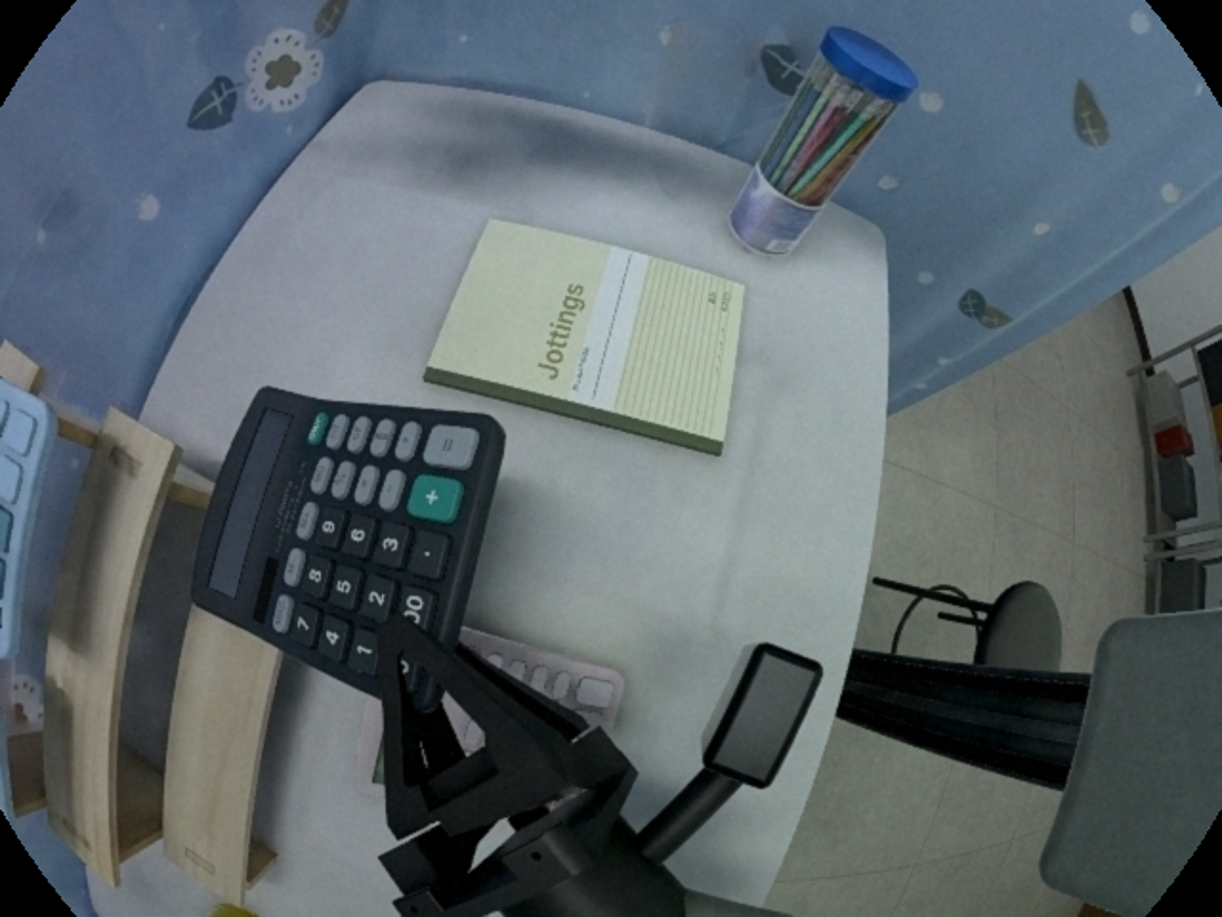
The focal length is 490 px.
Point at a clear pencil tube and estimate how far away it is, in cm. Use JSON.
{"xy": [783, 170], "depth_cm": 29.5}
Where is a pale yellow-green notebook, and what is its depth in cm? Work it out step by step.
Pixel: (514, 308)
Edge pixels: (454, 297), (734, 369)
Apparent span = √((734 - 454)² + (369 - 297)²) = 289 px
Physical span ≈ 21.2 cm
Depth = focal length × physical span / apparent span = 490 × 21.2 / 289 = 35.9 cm
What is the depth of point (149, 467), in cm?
16.7
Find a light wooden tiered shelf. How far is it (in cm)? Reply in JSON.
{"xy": [216, 740], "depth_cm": 18.8}
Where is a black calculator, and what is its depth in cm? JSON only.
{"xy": [293, 486], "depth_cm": 19.4}
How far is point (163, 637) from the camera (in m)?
0.239
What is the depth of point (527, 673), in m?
0.265
